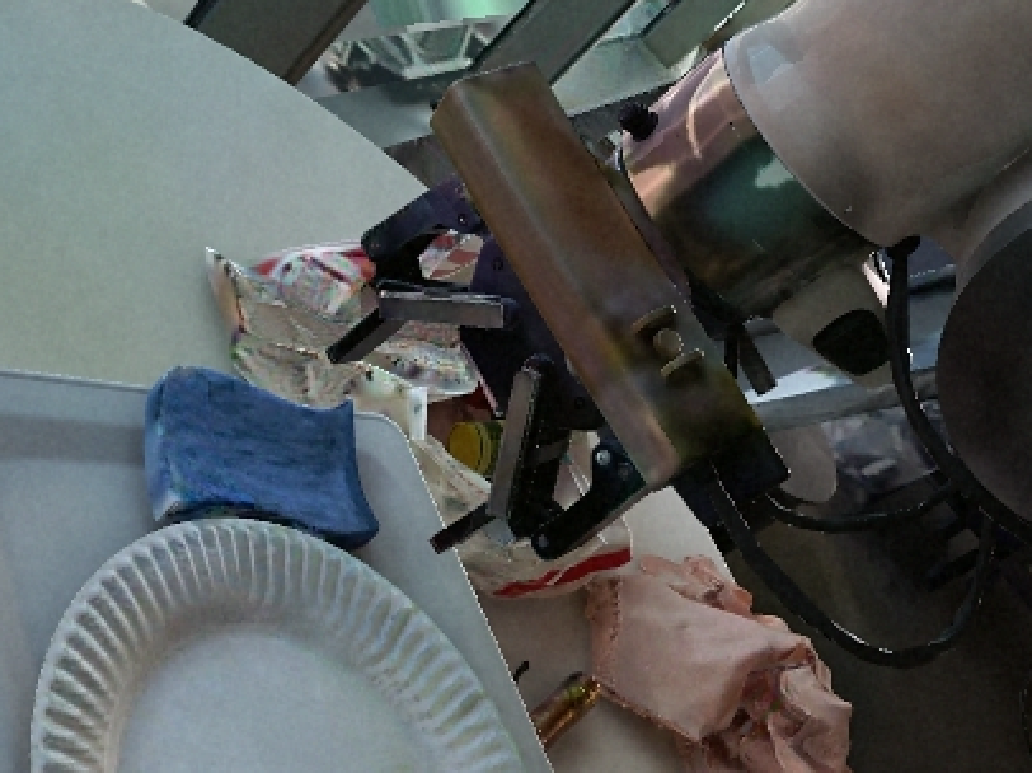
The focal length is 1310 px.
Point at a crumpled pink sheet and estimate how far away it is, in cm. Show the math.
Location: (659, 647)
Endpoints: (679, 750), (797, 636)
Apparent span = sqrt((797 - 679)^2 + (750 - 636)^2) = 164 px
Physical span: about 11.5 cm
Distance from the camera = focal length * physical span / apparent span = 1310 * 11.5 / 164 = 91.9 cm
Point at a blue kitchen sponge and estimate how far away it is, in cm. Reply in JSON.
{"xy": [199, 438], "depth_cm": 51.5}
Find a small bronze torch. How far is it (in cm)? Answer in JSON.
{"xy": [568, 715], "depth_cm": 81.4}
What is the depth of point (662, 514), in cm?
110.7
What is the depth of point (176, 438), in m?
0.51
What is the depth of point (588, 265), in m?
0.39
